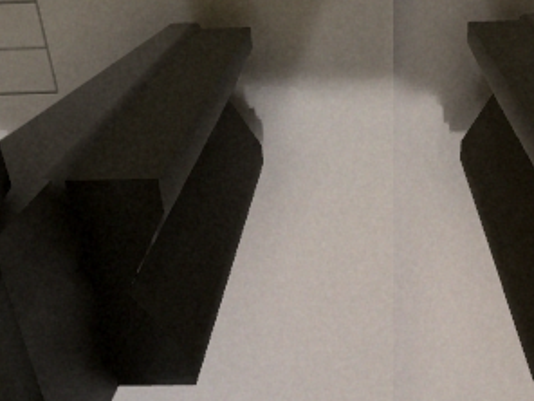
[request] How far in front of the tool tip does the spot at (x=258, y=340) sit along the approach axis, ignoring sideways offset?
[reply] 0.2 inches
[request] How far above or below the gripper's pointing line does the spot at (x=258, y=340) sit in the in-hand camera?
[reply] 2.0 inches down
[request] To line the hand up with the spot at (x=473, y=242), how far left or right, and how far up or down?
[reply] 0.9 inches right, then 1.2 inches down
